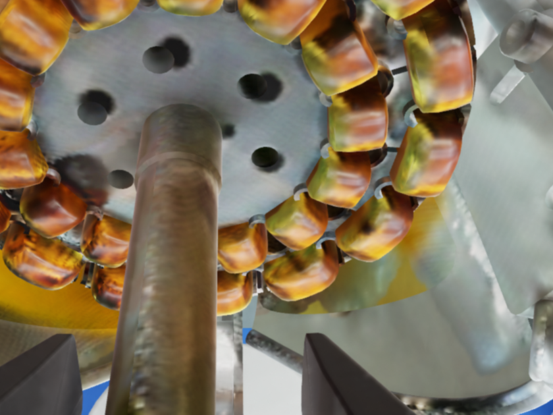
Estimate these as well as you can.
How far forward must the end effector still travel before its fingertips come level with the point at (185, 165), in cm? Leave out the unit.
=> 3.5
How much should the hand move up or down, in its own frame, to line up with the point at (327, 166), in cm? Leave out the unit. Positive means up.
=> 1.3
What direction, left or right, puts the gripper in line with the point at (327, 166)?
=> right
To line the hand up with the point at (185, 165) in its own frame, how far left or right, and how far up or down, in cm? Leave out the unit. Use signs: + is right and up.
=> [-0.3, 2.1]
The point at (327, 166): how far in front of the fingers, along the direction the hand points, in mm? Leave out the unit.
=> 54
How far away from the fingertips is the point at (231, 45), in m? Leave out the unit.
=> 0.064
